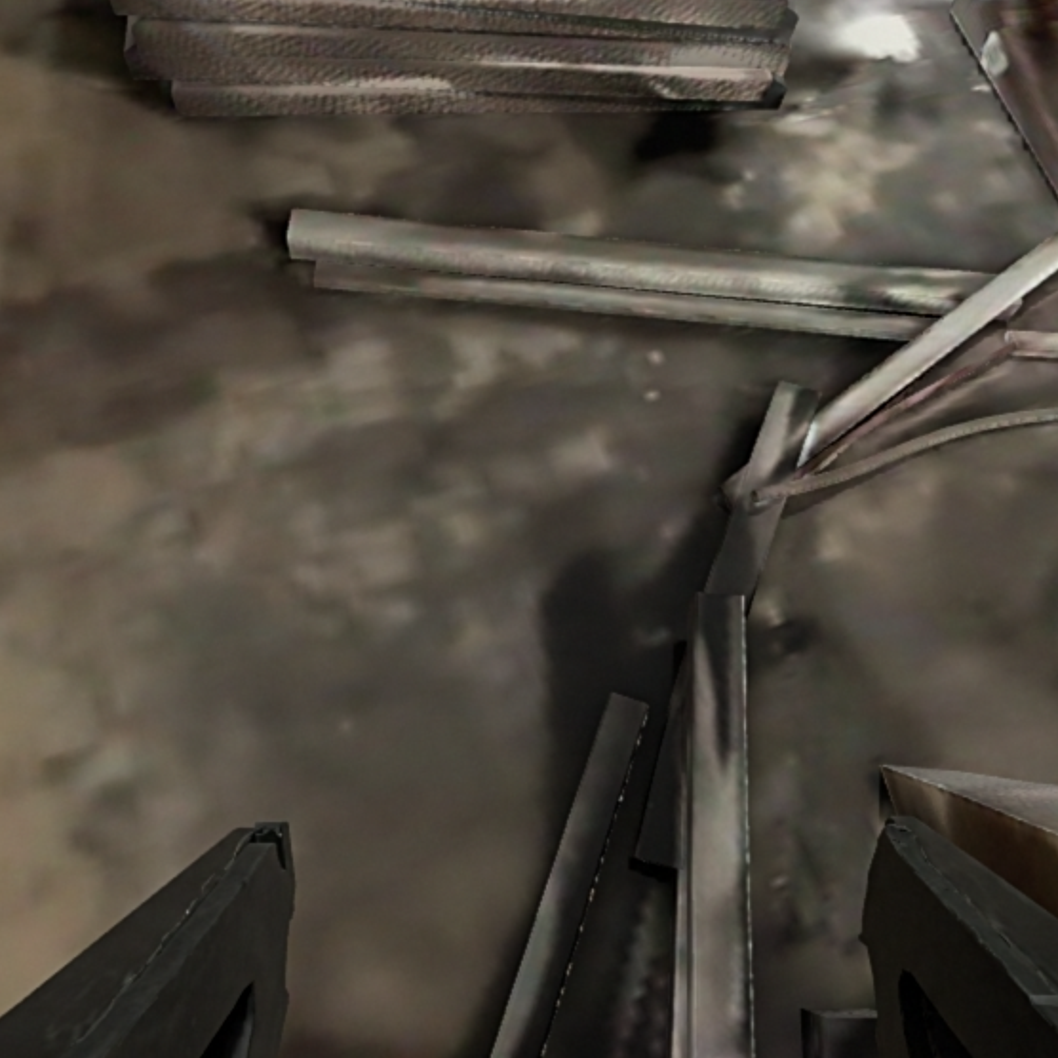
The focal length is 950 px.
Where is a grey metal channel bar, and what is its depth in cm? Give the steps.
Position in the image: (659, 257)
Endpoints: (287, 232), (972, 295)
Span in pixels = √((972 - 287)² + (295 - 232)²) = 688 px
Real span ≈ 31.0 cm
Distance from the camera = focal length · real span / span in pixels = 950 · 31.0 / 688 = 42.8 cm
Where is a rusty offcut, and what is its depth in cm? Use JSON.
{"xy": [1013, 27], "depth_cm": 50.6}
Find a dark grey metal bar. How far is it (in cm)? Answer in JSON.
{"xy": [777, 459], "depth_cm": 39.6}
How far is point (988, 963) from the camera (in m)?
0.068
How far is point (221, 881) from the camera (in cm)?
8.1
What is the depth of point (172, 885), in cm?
8.1
